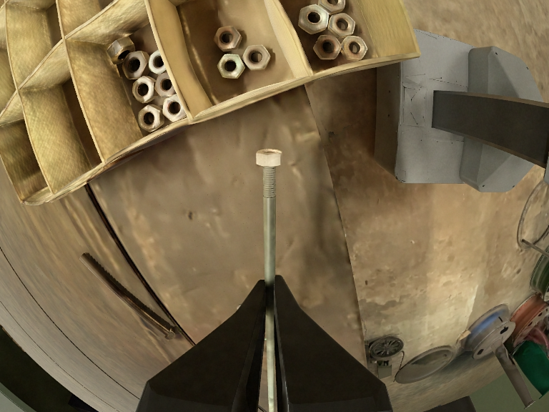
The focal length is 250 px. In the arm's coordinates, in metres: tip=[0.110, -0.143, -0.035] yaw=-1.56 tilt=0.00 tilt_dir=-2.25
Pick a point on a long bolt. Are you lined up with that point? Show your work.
Long bolt: at (114, 287)
Going straight down, the gripper lands at: (271, 241)
Gap right in the picture ≈ -0.125 m
Gap up in the picture ≈ -0.046 m
Picture right, in the arm's axes = (cos(yaw), sin(yaw)) = (cos(-1.56), sin(-1.56)) = (0.011, -1.000)
Picture up, in the arm's axes = (-sin(yaw), cos(yaw)) = (1.000, 0.011)
Move = gap right × picture right + gap up × picture up = -0.125 × (0.011, -1.000) + (-0.046) × (1.000, 0.011) = (-0.047, 0.124) m
Target = tip + move = (0.110, -0.143) + (-0.047, 0.124) = (0.063, -0.019) m
Length of the move = √((-0.047)² + 0.124²) = 0.133 m
Lined up (within 0.02 m)? 0.133 ≥ 0.02, so no
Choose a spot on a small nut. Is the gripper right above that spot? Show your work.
Small nut: at (229, 31)
Going straight down, the gripper lands at: (271, 241)
Gap right in the picture ≈ -0.019 m
Gap up in the picture ≈ 0.113 m
Picture right, in the arm's axes = (cos(yaw), sin(yaw)) = (cos(-1.56), sin(-1.56)) = (0.011, -1.000)
Picture up, in the arm's axes = (-sin(yaw), cos(yaw)) = (1.000, 0.011)
Move = gap right × picture right + gap up × picture up = -0.019 × (0.011, -1.000) + 0.113 × (1.000, 0.011) = (0.113, 0.020) m
Target = tip + move = (0.110, -0.143) + (0.113, 0.020) = (0.223, -0.123) m
Length of the move = √(0.113² + 0.020²) = 0.115 m
Lined up (within 0.02 m)? 0.115 ≥ 0.02, so no
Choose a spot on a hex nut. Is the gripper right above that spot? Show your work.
Hex nut: at (121, 46)
Going straight down, the gripper lands at: (271, 241)
Gap right in the picture ≈ -0.071 m
Gap up in the picture ≈ 0.114 m
Picture right, in the arm's axes = (cos(yaw), sin(yaw)) = (cos(-1.56), sin(-1.56)) = (0.011, -1.000)
Picture up, in the arm's axes = (-sin(yaw), cos(yaw)) = (1.000, 0.011)
Move = gap right × picture right + gap up × picture up = -0.071 × (0.011, -1.000) + 0.114 × (1.000, 0.011) = (0.113, 0.072) m
Target = tip + move = (0.110, -0.143) + (0.113, 0.072) = (0.223, -0.071) m
Length of the move = √(0.113² + 0.072²) = 0.134 m
Lined up (within 0.02 m)? 0.134 ≥ 0.02, so no
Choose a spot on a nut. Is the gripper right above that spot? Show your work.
Nut: at (309, 11)
Going straight down, the gripper lands at: (271, 241)
Gap right in the picture ≈ 0.017 m
Gap up in the picture ≈ 0.123 m
Picture right, in the arm's axes = (cos(yaw), sin(yaw)) = (cos(-1.56), sin(-1.56)) = (0.011, -1.000)
Picture up, in the arm's axes = (-sin(yaw), cos(yaw)) = (1.000, 0.011)
Move = gap right × picture right + gap up × picture up = 0.017 × (0.011, -1.000) + 0.123 × (1.000, 0.011) = (0.123, -0.016) m
Target = tip + move = (0.110, -0.143) + (0.123, -0.016) = (0.233, -0.159) m
Length of the move = √(0.123² + (-0.016)²) = 0.124 m
Lined up (within 0.02 m)? 0.124 ≥ 0.02, so no
